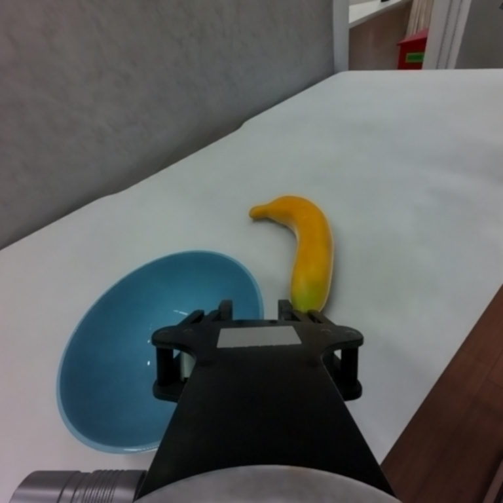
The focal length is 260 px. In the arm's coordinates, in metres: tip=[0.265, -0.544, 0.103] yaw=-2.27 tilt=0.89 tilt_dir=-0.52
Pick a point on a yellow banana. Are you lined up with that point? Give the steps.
Yellow banana: pixel (315, 253)
Going straight down, the gripper lands at: (258, 323)
Offset right in the picture ≈ 0.053 m
Offset up in the picture ≈ 0.077 m
Picture right, in the arm's axes = (cos(yaw), sin(yaw)) = (cos(-2.27), sin(-2.27)) = (-0.644, -0.765)
Picture up, in the arm's axes = (-sin(yaw), cos(yaw)) = (0.765, -0.644)
Move = offset right · picture right + offset up · picture up = 0.053 · (-0.644, -0.765) + 0.077 · (0.765, -0.644) = (0.025, -0.090) m
New position = tip + move = (0.265, -0.544) + (0.025, -0.090) = (0.290, -0.634) m
Distance to move = √(0.025² + (-0.090)²) = 0.093 m
Lined up (within 0.02 m)? 0.093 ≥ 0.02, so no
